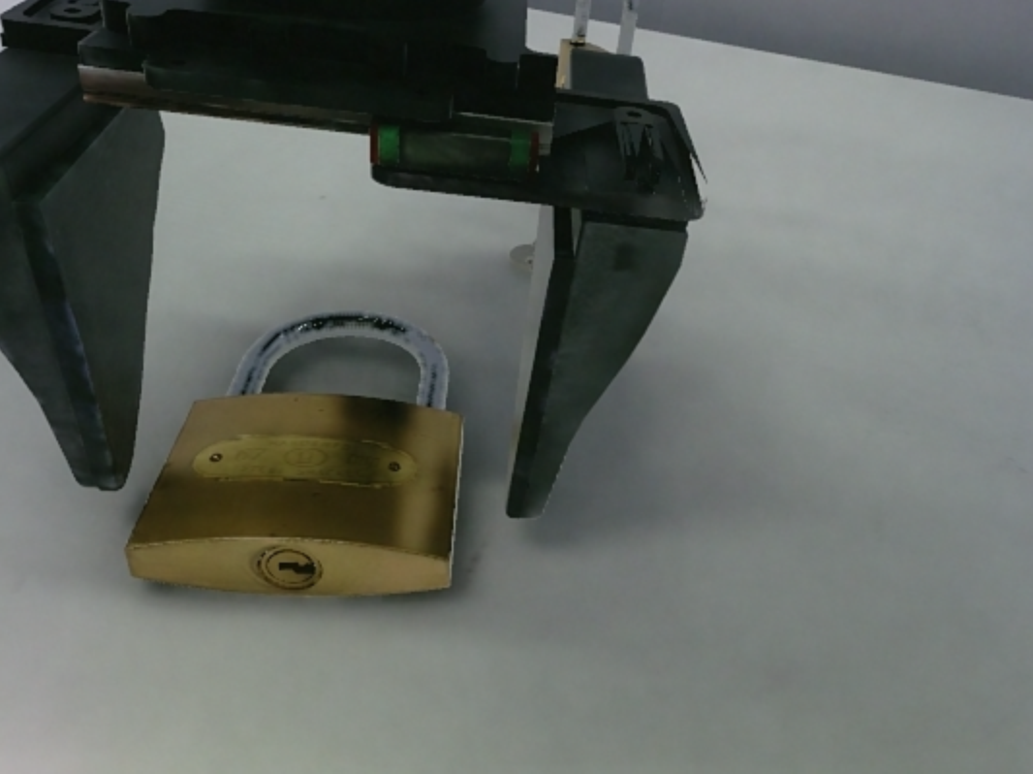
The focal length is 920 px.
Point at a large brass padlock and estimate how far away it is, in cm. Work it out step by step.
Pixel: (249, 489)
Opposite edges: (174, 440), (460, 465)
Size in the image = √((460 - 174)² + (465 - 440)²) = 287 px
Real size ≈ 6.7 cm
Depth = focal length · real size / size in the image = 920 · 6.7 / 287 = 21.5 cm
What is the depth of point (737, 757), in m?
0.185
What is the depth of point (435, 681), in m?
0.190
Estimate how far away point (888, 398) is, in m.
0.298
